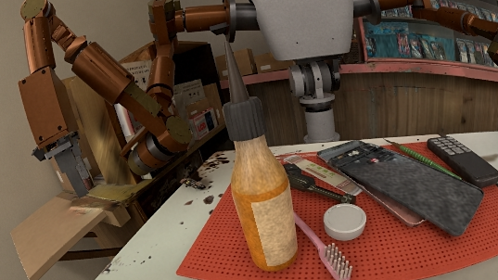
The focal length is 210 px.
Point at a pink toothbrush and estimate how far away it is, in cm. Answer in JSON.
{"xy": [343, 276], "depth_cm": 10.2}
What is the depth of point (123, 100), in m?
0.286
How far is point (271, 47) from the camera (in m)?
0.557
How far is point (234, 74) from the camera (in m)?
0.089
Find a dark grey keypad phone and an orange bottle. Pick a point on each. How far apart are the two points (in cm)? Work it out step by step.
Dark grey keypad phone: pixel (483, 178), depth: about 10.7 cm
Orange bottle: pixel (261, 197), depth: about 10.0 cm
Offset across the image: about 21.2 cm
Depth offset = 10.7 - 10.0 = 0.7 cm
Total distance = sqrt(offset across the image^2 + depth offset^2) = sqrt(21.2^2 + 0.7^2) = 21.2 cm
